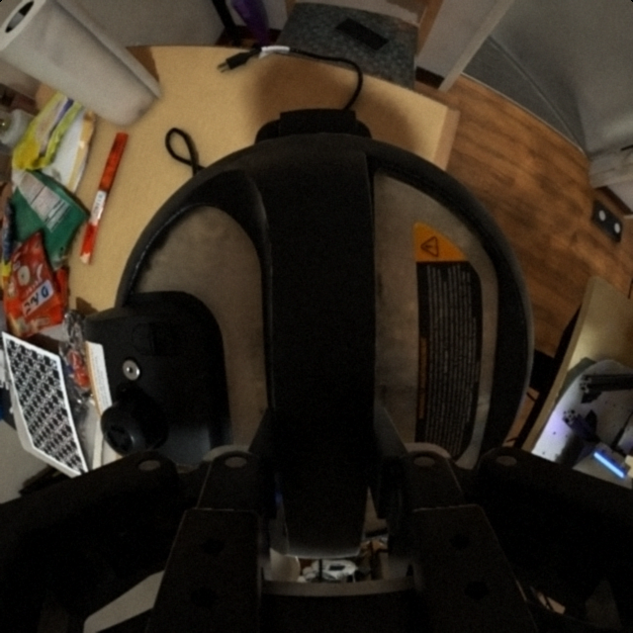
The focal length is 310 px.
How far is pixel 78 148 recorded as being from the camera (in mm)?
364

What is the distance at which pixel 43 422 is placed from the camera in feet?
1.405

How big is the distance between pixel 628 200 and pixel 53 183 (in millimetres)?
2200

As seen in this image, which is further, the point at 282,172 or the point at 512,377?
the point at 512,377

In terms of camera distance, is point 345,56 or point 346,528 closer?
point 346,528

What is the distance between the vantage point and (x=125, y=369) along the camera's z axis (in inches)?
4.94

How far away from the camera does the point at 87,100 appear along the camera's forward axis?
0.268 meters

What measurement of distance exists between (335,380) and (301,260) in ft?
0.118

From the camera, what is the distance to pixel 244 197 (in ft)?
0.401

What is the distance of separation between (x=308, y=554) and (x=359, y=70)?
53.3 cm

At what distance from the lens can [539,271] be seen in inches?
45.01

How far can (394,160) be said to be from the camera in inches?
5.01

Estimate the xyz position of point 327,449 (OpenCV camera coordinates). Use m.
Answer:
(0.003, 0.040, 0.088)

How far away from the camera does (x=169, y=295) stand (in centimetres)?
13.4

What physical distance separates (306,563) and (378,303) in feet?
6.191

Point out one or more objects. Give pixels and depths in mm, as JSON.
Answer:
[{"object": "steam valve", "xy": [148, 424], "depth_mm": 118}, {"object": "yellow snack bag", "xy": [63, 110], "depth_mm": 324}, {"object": "white paper roll", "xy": [106, 72], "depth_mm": 245}, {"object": "small red packet", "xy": [108, 179], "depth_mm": 383}]

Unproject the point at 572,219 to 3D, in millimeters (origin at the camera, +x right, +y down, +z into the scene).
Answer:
(1265, -482, 1097)

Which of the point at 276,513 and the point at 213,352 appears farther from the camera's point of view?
the point at 213,352
